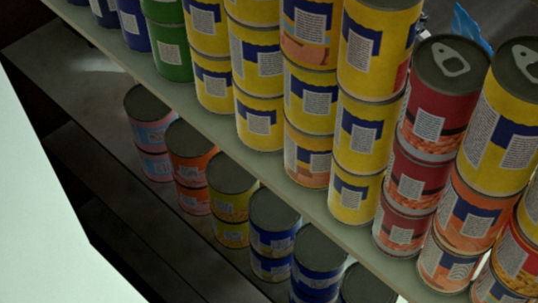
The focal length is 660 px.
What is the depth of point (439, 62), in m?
0.427
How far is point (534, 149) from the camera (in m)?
0.399
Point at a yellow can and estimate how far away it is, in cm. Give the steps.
Location: (383, 34)
Opposite edges: (341, 20), (415, 37)
Apparent size = sqrt((415 - 341)**2 + (37 - 20)**2) = 76 px
Real size ~ 5.0 cm
Depth = focal length * real size / apparent size = 660 * 5.0 / 76 = 43.4 cm
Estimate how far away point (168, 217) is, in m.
1.291
